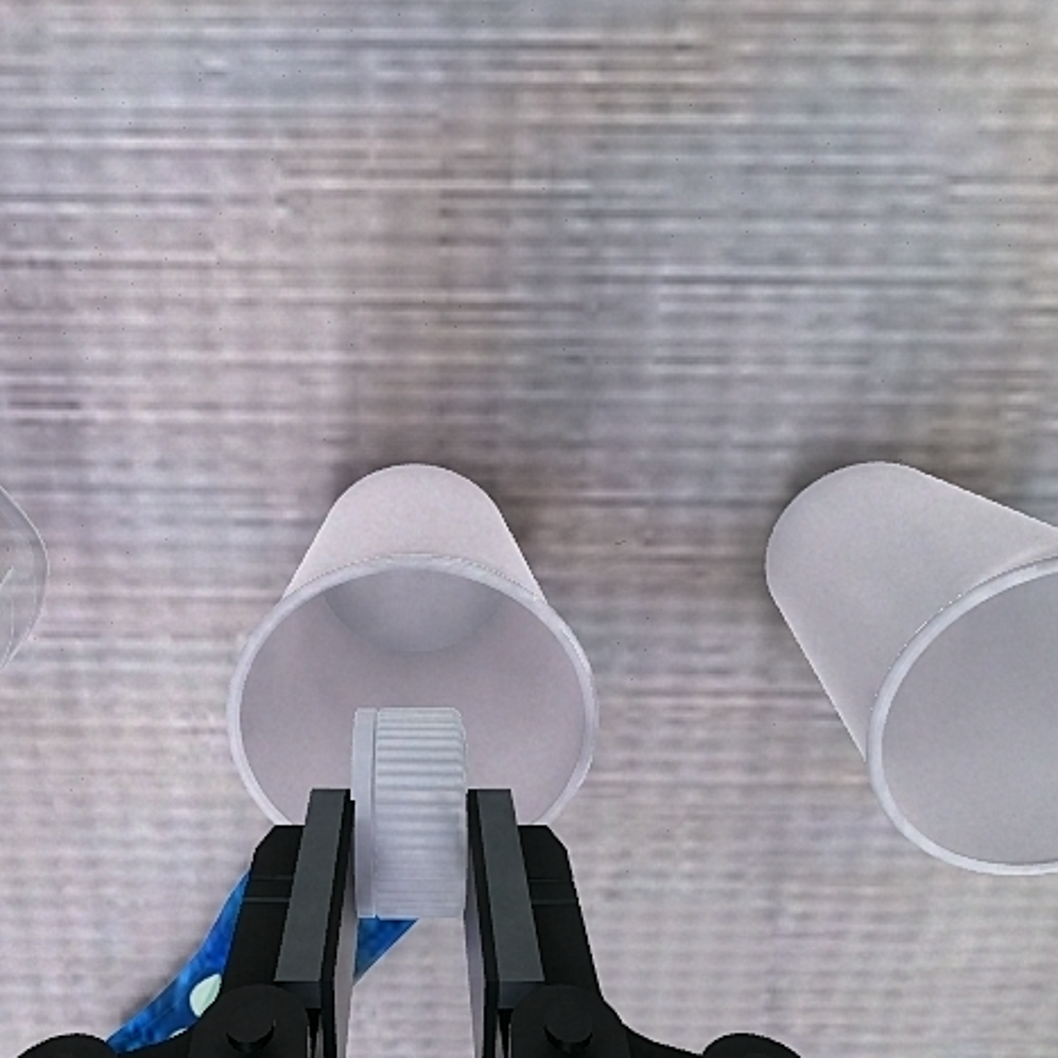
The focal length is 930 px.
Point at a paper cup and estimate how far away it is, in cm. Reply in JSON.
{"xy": [1016, 762], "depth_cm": 20.3}
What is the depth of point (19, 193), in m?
0.216
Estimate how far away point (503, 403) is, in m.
0.234
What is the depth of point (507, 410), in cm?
23.4
